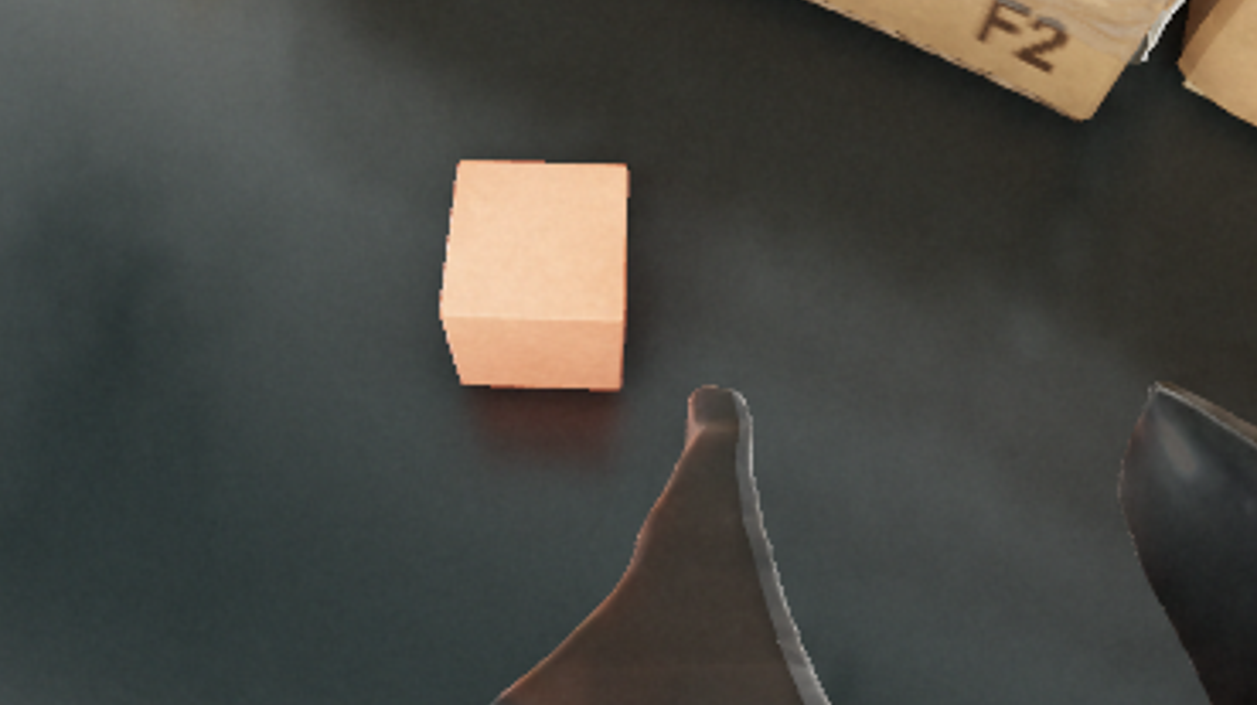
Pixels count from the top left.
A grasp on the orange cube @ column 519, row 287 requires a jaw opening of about 0.034m.
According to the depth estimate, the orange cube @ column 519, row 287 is 0.182m from the camera.
